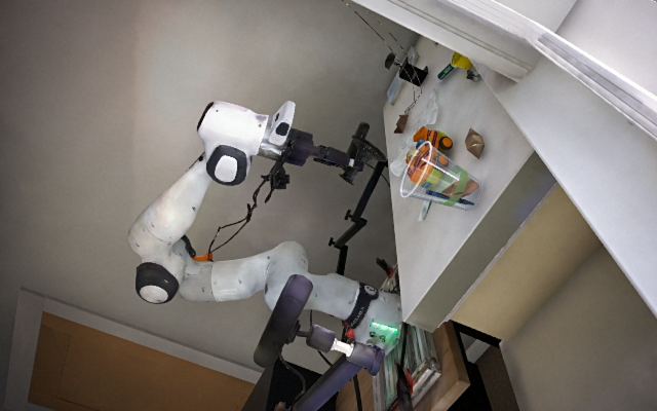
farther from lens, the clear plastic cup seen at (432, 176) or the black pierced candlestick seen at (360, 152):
black pierced candlestick
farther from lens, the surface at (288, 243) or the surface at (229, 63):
surface at (229, 63)
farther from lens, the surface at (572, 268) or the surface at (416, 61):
surface at (416, 61)
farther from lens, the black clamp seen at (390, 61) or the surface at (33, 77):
surface at (33, 77)
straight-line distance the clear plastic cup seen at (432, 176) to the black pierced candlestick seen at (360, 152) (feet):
1.1
